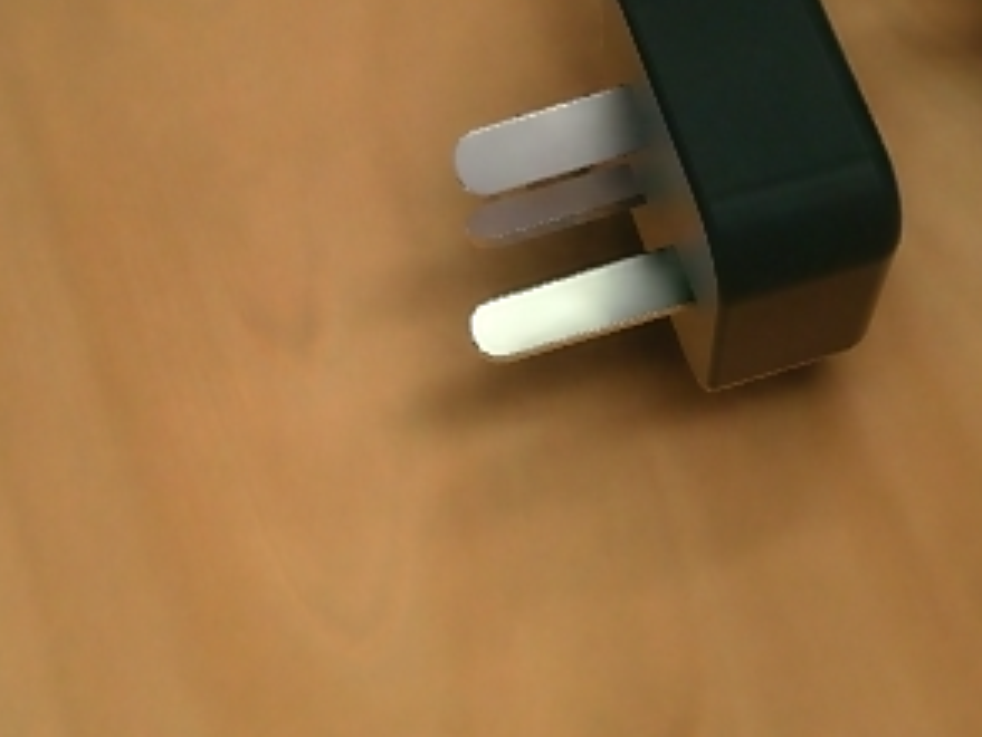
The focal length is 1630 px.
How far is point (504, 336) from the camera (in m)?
0.152
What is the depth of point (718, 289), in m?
0.139
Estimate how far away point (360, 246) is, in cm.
17.9
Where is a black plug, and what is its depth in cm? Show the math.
Position in the image: (742, 45)
Edges: (563, 103), (891, 273)
Apparent size = sqrt((891 - 563)**2 + (273 - 103)**2) = 369 px
Actual size ~ 3.4 cm
Depth = focal length * actual size / apparent size = 1630 * 3.4 / 369 = 15.0 cm
